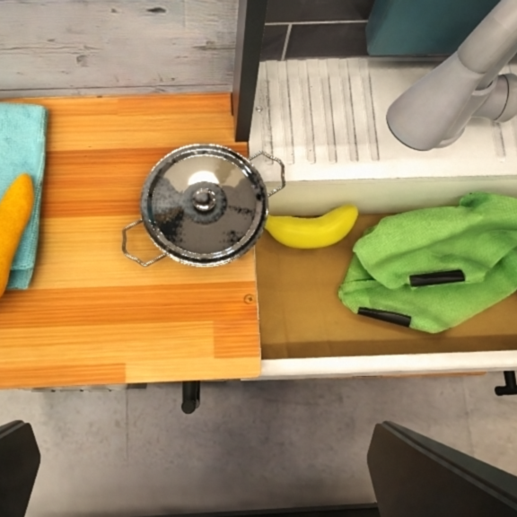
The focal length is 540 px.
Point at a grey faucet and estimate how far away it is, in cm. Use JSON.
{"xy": [409, 124], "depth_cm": 31.3}
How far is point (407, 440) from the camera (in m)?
0.084
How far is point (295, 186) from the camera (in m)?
0.475
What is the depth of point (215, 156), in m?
0.429
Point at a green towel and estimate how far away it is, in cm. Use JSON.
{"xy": [481, 248], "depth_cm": 51.9}
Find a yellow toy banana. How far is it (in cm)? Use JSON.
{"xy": [309, 231], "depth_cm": 51.6}
